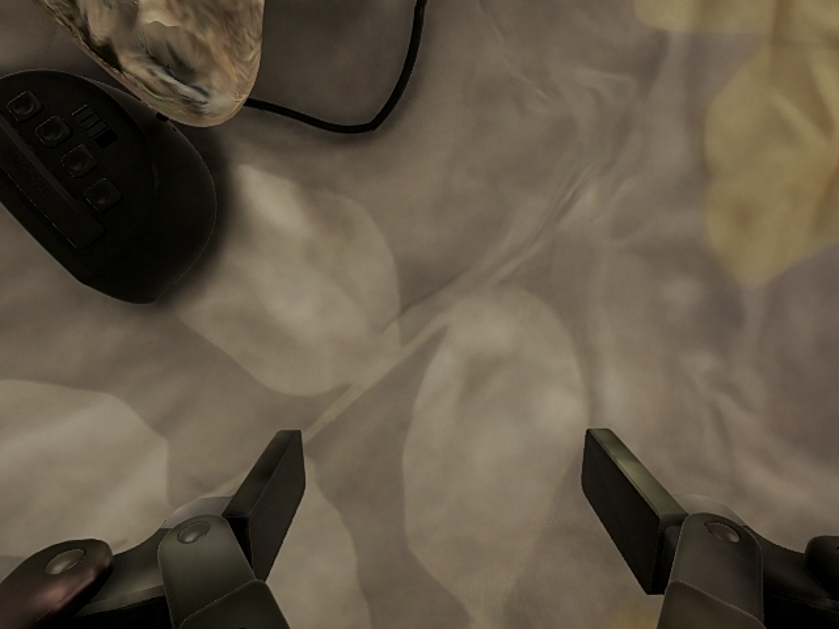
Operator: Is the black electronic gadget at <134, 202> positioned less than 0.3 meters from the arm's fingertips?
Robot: yes
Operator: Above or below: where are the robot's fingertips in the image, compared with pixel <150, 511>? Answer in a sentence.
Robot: In the image, the robot's fingertips are above pixel <150, 511>.
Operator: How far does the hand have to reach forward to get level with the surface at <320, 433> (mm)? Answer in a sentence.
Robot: In the gripper's forward direction, the gap from the tips to the surface at <320, 433> measures 43 millimeters.
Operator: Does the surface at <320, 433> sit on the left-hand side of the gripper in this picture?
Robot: yes
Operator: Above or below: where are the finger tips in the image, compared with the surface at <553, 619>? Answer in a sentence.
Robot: In the image, the finger tips are above the surface at <553, 619>.
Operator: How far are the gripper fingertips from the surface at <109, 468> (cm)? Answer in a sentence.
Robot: From the end effector fingertips to the surface at <109, 468> it is 16.3 centimeters.
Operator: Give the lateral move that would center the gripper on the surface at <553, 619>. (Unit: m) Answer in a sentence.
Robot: The lateral move that lines the hand up with the surface at <553, 619> is 0.050 meters to the right.
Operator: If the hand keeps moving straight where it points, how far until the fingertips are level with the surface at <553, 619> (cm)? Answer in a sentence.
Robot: Along the gripper's pointing direction, the surface at <553, 619> lies ahead of the fingertips by 1.4 centimeters.
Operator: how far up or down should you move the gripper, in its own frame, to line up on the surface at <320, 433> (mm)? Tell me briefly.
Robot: It's 24 millimeters down.
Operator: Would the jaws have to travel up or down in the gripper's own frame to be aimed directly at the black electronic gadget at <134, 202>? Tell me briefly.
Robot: The gripper should go up.
